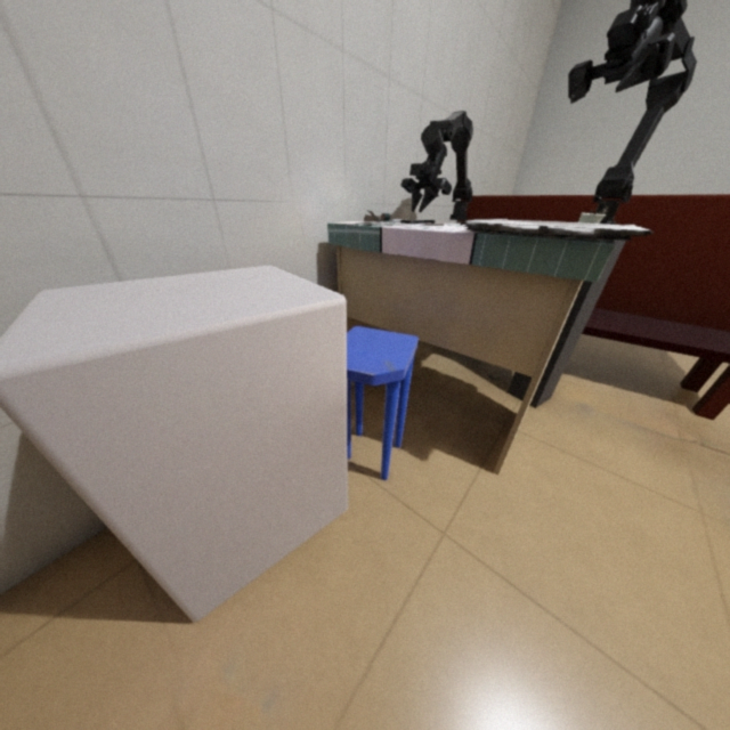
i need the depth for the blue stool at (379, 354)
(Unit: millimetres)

701 mm

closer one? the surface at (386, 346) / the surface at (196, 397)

the surface at (196, 397)

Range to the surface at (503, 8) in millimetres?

1386 mm

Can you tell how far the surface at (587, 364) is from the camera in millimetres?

1588 mm

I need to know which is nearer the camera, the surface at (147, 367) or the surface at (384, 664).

the surface at (147, 367)

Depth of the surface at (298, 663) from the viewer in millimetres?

535 mm

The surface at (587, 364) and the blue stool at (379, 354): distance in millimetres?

1573 mm

